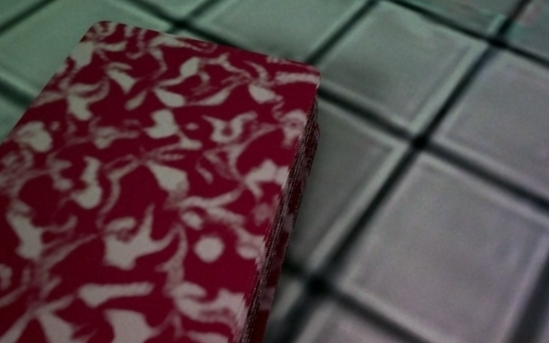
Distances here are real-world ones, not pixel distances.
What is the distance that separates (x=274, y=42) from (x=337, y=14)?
23 millimetres

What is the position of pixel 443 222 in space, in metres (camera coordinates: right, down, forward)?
(0.038, 0.011, 0.136)

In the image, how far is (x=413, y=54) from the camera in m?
0.171

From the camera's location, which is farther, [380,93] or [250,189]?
[380,93]

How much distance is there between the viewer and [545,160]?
5.81 inches

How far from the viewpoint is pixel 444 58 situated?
6.70 inches

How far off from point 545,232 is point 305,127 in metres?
0.059

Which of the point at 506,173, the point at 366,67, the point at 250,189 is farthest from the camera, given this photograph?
the point at 366,67

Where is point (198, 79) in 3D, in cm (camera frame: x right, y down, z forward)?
(-1.7, -2.1, 13.7)

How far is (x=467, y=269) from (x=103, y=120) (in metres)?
0.083

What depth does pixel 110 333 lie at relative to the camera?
10.0 cm

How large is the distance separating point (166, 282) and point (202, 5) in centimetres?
10.2

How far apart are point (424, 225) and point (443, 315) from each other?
2.1 cm

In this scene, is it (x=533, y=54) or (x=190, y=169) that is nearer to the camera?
(x=190, y=169)

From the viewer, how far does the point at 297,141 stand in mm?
127

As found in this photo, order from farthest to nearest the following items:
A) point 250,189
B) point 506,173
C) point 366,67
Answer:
point 366,67
point 506,173
point 250,189

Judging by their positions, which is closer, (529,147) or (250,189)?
(250,189)

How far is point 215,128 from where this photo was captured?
0.421ft

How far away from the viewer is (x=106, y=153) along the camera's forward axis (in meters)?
0.123

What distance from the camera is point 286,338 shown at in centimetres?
11.8

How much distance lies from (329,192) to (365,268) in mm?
21

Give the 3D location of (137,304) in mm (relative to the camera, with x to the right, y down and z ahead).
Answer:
(-23, 23, 103)

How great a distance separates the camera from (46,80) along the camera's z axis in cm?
16.0
